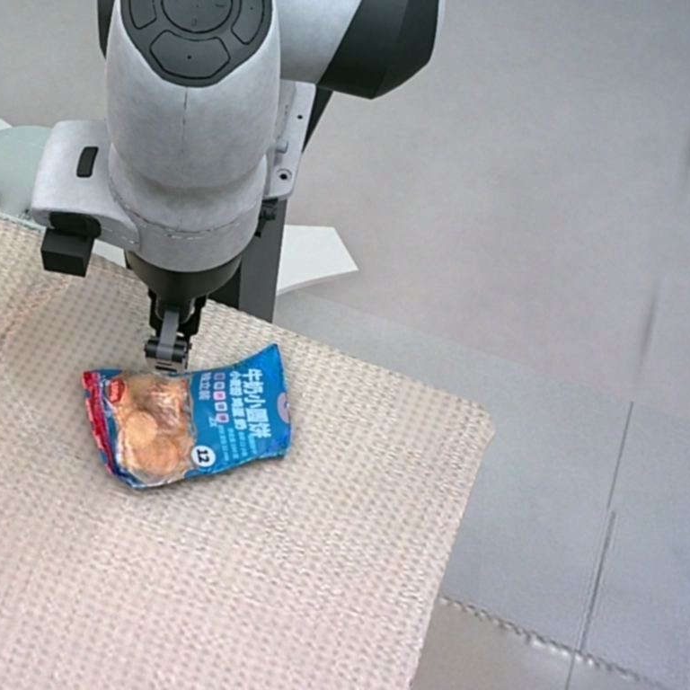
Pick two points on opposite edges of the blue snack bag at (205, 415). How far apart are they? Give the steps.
Real span ≈ 17.4 cm
Endpoints: (93, 432), (287, 403)
Apparent span = √((287 − 93)² + (432 − 403)²) = 196 px
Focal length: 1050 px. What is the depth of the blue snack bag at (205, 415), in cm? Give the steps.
Depth = focal length × real span / apparent span = 1050 × 17.4 / 196 = 93.2 cm
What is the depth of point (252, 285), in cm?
121.0
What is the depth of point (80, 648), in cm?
86.4
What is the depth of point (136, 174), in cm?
54.4
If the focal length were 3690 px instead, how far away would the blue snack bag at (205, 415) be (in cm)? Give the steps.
Depth = focal length × real span / apparent span = 3690 × 17.4 / 196 = 327.6 cm
